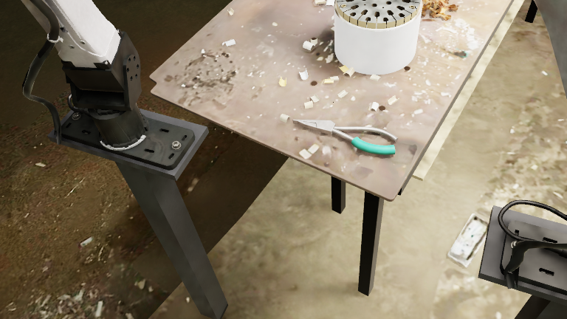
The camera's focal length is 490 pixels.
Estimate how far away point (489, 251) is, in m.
0.56
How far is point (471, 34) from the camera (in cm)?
81.7
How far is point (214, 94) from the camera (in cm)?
78.1
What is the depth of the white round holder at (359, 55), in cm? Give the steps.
Actual size ≈ 12.6 cm
Edges: (334, 37), (417, 37)
Size in pixels = 417 - 334 = 83 px
Distance from the camera = focal length × actual size / size in pixels = 490 × 12.6 / 83 = 74.4 cm
